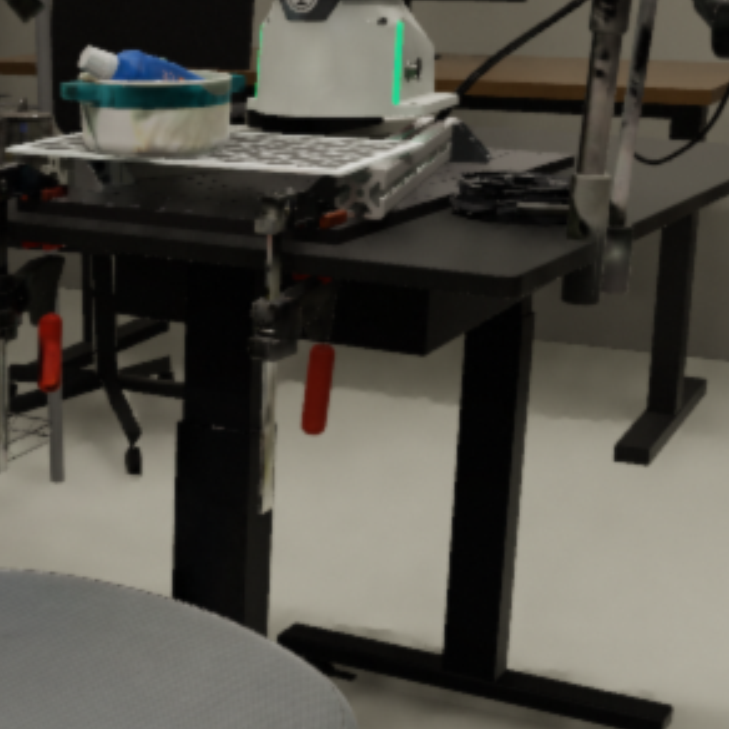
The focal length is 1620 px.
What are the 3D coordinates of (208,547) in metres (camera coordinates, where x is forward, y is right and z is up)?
(1.441, -0.139, -0.164)

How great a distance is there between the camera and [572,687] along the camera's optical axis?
2.16 metres

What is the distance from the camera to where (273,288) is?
48.15 inches

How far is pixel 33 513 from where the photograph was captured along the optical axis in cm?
290.6

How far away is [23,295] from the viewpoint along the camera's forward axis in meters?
1.36

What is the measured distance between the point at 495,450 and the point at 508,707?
1.232 feet

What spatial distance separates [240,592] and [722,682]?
110.8 centimetres

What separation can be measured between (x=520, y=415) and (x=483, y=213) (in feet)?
2.49

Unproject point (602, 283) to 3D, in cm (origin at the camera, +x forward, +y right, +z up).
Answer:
(135.2, 19.3, 6.5)

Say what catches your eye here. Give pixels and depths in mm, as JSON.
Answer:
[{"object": "white pot", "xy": [131, 113], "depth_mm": 1278}, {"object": "checkered calibration board", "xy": [340, 161], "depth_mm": 1300}]

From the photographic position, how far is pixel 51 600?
1.14m

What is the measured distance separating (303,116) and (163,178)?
14.3cm

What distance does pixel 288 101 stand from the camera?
1502 mm

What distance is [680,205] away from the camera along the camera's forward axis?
155.3 centimetres

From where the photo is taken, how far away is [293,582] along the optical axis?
8.615 feet
